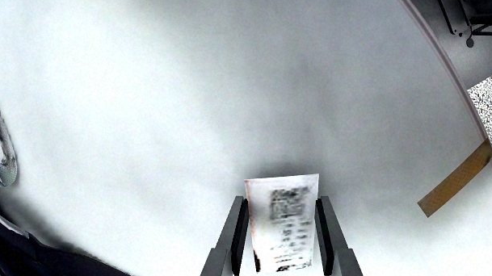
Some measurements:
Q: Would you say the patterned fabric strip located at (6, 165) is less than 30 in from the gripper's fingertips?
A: yes
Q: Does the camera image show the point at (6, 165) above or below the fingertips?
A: above
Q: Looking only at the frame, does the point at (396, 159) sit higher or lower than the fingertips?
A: higher
